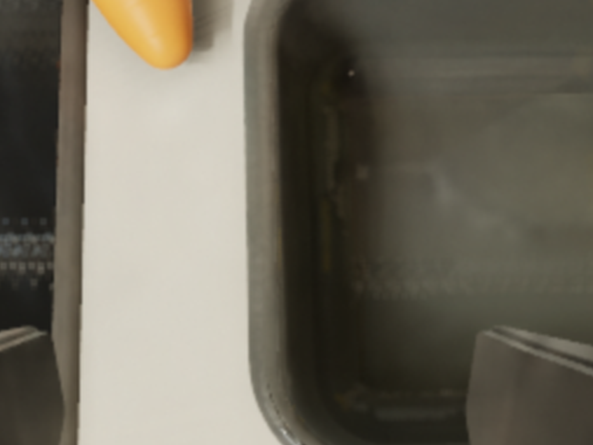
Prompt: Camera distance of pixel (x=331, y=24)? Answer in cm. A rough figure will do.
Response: 40 centimeters

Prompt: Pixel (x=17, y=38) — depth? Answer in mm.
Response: 363 millimeters

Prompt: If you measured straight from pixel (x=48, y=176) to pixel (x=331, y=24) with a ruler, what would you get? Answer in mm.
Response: 117 millimeters

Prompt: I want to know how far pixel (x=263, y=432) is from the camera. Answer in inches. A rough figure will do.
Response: 13 inches

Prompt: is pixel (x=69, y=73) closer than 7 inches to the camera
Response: no

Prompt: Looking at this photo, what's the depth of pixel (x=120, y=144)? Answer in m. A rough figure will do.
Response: 0.36 meters

